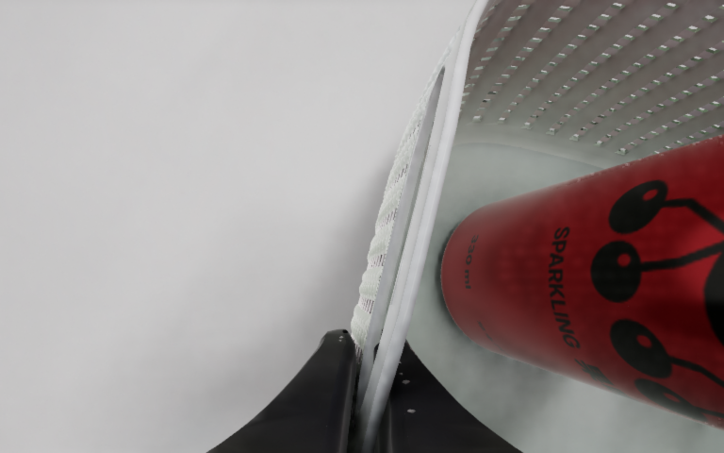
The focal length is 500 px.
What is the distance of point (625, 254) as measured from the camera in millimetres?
88

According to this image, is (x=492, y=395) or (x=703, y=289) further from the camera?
(x=492, y=395)

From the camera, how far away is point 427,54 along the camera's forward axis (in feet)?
0.774

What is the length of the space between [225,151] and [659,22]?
0.167 metres

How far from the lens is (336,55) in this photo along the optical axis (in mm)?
230

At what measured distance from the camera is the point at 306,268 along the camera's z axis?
223 mm

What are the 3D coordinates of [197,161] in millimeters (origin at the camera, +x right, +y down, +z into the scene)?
(-73, -29, 219)

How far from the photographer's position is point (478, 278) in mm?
146

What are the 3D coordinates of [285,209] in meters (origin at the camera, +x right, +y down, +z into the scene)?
(-0.035, -0.007, 0.223)

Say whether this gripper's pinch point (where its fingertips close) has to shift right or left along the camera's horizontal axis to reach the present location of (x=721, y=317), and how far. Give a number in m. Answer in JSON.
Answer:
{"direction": "right", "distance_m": 0.051}

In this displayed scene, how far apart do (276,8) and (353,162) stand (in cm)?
7.9

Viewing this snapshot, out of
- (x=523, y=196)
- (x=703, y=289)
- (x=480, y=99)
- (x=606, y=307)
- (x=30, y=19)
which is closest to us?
(x=703, y=289)

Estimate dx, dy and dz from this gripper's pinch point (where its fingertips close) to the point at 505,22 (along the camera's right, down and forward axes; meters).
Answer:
(0.037, -0.085, 0.014)

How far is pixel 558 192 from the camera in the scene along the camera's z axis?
125mm

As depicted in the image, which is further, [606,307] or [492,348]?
[492,348]

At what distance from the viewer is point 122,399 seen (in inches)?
8.25

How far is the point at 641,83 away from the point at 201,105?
172 millimetres

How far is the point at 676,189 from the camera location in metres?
0.083

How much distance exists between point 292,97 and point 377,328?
0.498ft

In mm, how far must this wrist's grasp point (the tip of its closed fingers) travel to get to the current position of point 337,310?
110

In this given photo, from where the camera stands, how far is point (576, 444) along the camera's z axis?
0.623 feet

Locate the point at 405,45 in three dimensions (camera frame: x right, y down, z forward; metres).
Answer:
(0.021, -0.086, 0.235)

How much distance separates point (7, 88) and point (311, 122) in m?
0.129

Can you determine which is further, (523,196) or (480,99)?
(480,99)

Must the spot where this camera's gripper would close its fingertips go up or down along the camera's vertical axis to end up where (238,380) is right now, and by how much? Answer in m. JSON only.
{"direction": "down", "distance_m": 0.035}

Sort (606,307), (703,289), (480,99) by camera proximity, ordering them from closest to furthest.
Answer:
(703,289)
(606,307)
(480,99)

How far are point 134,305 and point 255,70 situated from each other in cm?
11.6
